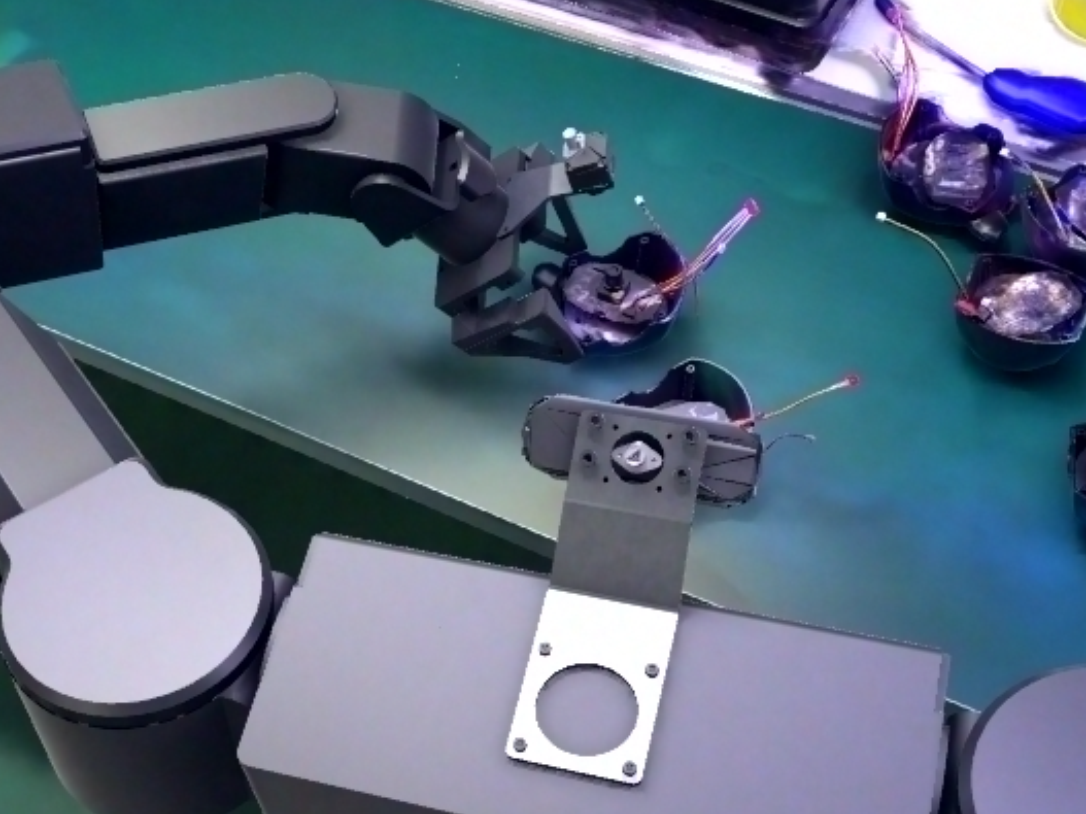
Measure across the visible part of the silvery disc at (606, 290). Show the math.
Physical size ≈ 6.4 cm
Edges: (573, 274), (655, 315)
Size in the image = √((655 - 573)² + (315 - 274)²) = 92 px
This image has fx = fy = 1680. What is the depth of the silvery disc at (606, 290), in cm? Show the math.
Distance from the camera = focal length × physical size / size in the image = 1680 × 6.4 / 92 = 116.9 cm
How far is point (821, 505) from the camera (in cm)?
105.2
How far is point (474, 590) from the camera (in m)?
0.69
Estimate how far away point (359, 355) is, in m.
1.16
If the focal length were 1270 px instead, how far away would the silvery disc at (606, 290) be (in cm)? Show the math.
Distance from the camera = focal length × physical size / size in the image = 1270 × 6.4 / 92 = 88.3 cm
